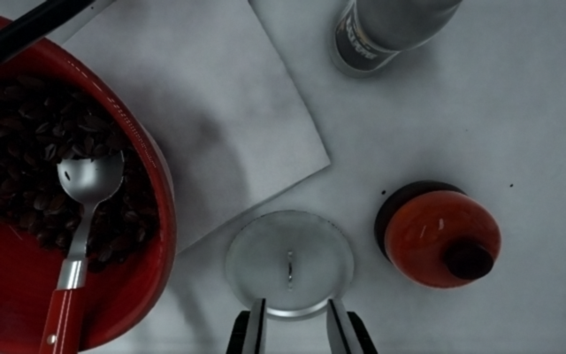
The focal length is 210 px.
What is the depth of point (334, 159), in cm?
14.8
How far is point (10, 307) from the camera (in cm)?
12.5
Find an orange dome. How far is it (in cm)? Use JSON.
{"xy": [424, 251], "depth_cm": 12.5}
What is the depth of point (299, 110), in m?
0.135
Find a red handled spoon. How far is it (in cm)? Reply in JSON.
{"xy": [60, 339], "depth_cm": 10.5}
